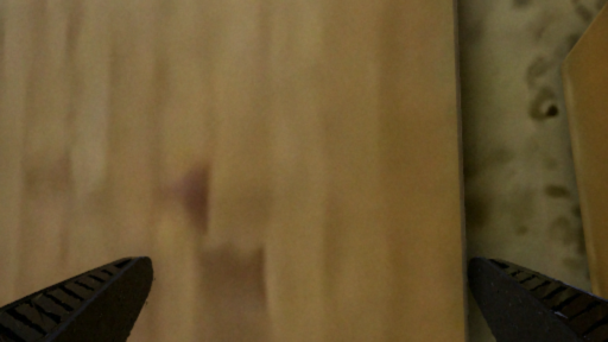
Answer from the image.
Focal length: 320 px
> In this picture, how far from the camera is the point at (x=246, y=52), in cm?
11.5 centimetres
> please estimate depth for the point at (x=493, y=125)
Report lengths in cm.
10.9 centimetres
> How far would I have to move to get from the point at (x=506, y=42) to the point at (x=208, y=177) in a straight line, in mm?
113 millimetres
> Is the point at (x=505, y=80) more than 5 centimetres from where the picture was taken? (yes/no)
yes
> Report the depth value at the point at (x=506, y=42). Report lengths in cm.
11.0 centimetres
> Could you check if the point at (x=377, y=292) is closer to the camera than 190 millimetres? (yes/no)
yes
